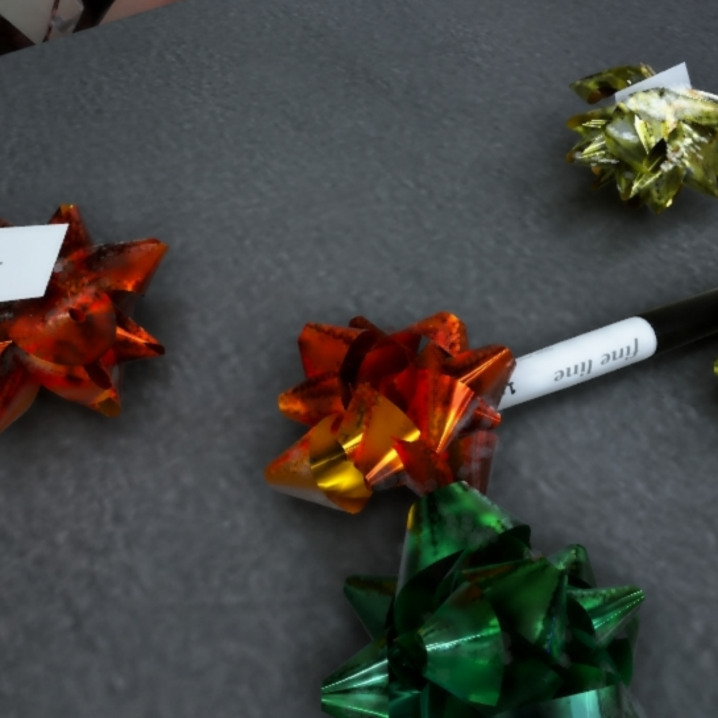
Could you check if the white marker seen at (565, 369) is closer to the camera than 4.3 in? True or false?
false
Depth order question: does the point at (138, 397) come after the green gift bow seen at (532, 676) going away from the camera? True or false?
true
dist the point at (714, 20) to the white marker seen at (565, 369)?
9.0 in
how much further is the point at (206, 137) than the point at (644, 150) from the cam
2.1 in
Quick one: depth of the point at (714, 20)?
11.1 in
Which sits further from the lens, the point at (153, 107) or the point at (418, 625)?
the point at (153, 107)
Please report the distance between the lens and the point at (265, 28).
10.4 in
